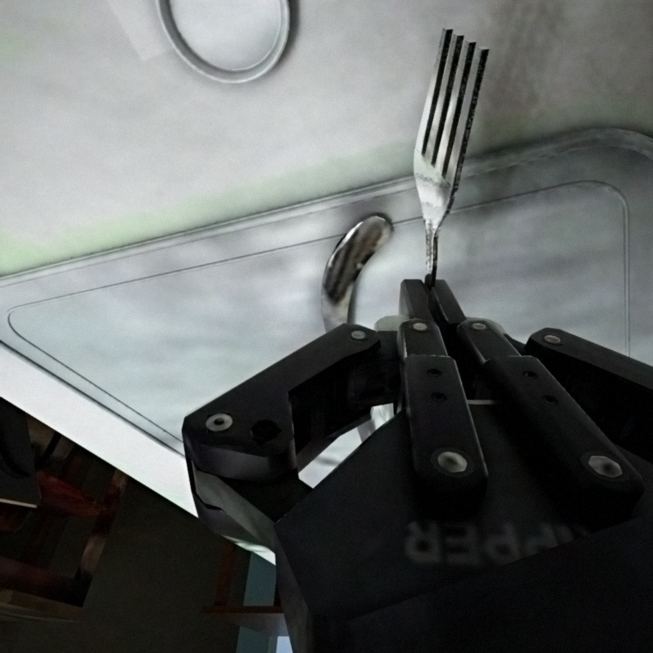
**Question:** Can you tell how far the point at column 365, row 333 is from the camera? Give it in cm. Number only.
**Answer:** 12

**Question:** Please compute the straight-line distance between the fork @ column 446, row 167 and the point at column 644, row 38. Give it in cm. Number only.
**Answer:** 10

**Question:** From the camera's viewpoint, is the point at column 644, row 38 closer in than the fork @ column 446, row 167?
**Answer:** No.

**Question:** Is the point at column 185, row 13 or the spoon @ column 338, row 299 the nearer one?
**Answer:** point at column 185, row 13

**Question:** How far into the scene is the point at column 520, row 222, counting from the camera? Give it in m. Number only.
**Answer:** 0.20

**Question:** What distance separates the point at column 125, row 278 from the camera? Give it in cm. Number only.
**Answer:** 24

